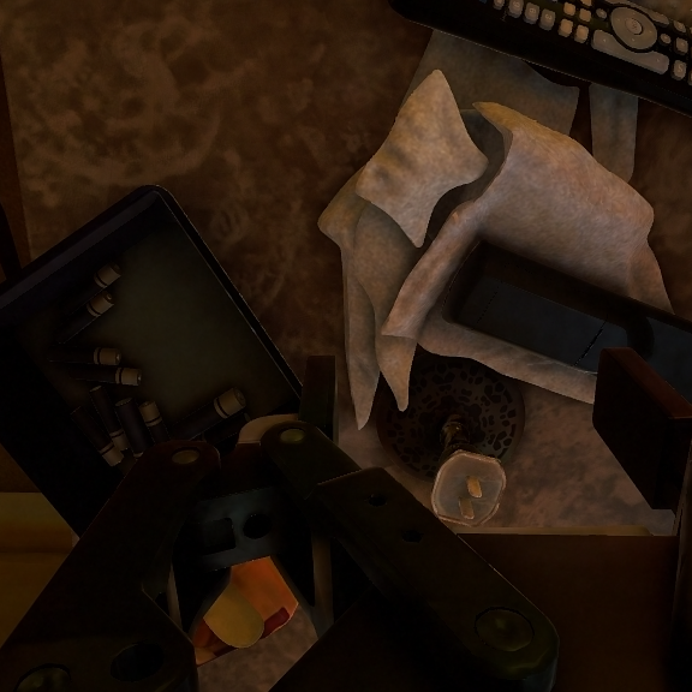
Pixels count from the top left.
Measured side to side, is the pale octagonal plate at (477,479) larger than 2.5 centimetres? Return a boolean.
True

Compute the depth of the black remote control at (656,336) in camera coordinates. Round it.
Looks like 0.38 metres.

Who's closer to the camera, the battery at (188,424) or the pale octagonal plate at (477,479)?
It's the pale octagonal plate.

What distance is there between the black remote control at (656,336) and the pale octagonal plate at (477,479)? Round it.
It comes to 0.14 metres.

